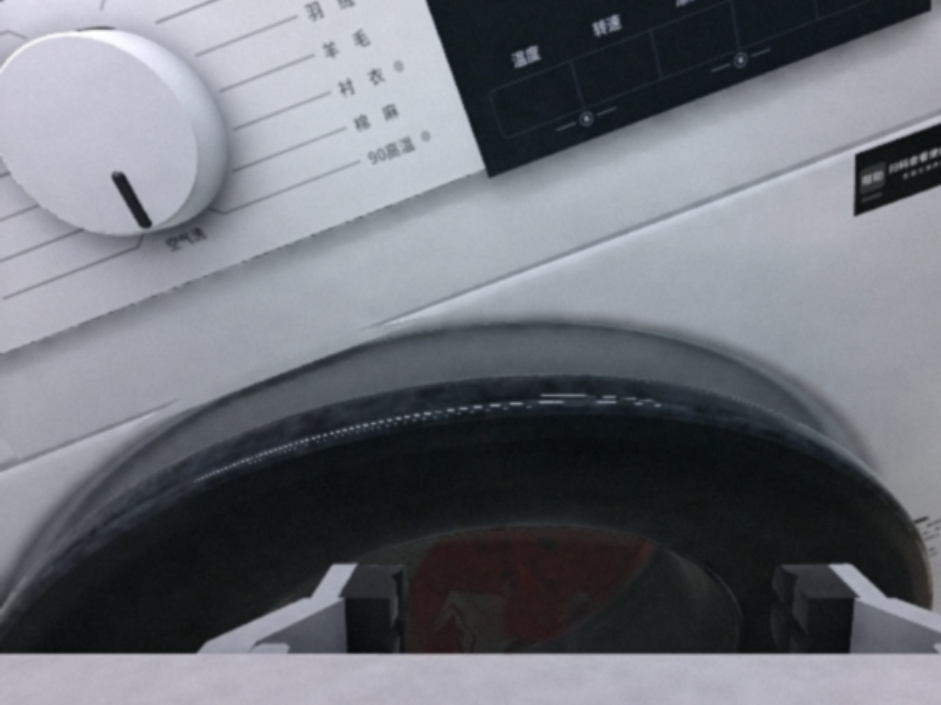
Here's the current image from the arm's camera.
Compute the distance along the gripper's forward axis from the finger tips to the point at (697, 553).
16.8 cm
Based on the hand-eye camera, up or down to aim at the point at (32, 369)?
Up
The point at (697, 553): left or right of the hand?
Right
